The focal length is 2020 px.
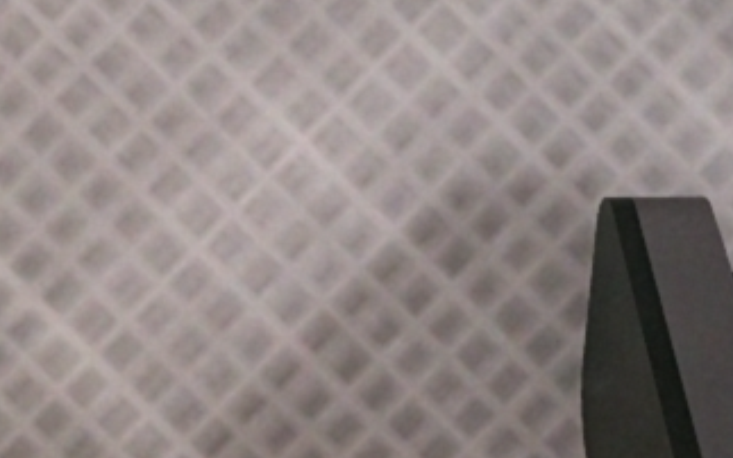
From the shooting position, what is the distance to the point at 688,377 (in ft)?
0.392

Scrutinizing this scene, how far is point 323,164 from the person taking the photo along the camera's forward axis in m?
0.148

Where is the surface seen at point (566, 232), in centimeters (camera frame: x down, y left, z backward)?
(0.0, -1.5, -14.9)

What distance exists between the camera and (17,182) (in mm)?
148

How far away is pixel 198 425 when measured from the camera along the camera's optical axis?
0.150 metres

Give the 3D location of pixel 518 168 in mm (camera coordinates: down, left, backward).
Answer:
(-4, -11, -149)

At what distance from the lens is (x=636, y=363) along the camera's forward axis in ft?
0.410

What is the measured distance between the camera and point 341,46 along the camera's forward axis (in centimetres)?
14.7

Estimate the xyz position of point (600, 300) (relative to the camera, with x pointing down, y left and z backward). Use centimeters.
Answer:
(0.5, -1.6, -13.8)

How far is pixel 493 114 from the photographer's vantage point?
148 millimetres

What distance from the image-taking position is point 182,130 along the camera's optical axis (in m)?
0.148

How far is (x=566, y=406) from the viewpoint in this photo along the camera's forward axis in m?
0.151
